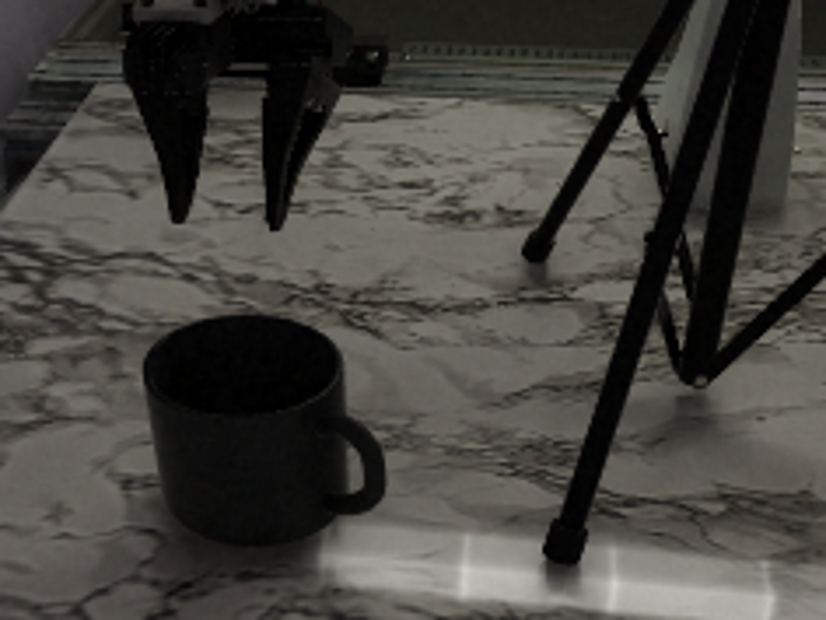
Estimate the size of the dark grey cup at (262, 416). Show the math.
Actual size ≈ 12.1 cm
Endpoints: (246, 315), (284, 546)
Apparent size = √((284 − 246)² + (546 − 315)²) = 234 px
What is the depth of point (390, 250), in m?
0.859
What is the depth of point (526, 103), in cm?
104.4
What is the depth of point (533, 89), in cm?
107.0
